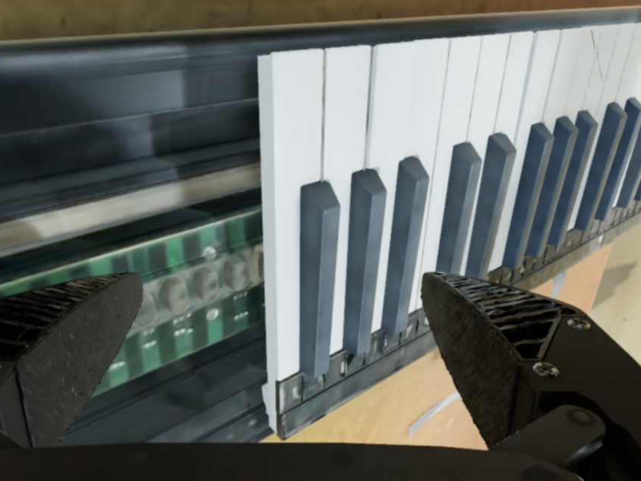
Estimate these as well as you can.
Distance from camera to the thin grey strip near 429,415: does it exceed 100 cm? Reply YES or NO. NO
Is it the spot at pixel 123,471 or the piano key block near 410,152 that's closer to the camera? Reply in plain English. Between the spot at pixel 123,471 and the piano key block near 410,152, the one closer to the camera is the spot at pixel 123,471.
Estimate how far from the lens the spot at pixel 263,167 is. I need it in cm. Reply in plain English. Judging by eye, the spot at pixel 263,167 is 19.3 cm from the camera.
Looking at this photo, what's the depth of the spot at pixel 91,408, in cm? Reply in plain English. The camera sees the spot at pixel 91,408 at a depth of 22.5 cm.
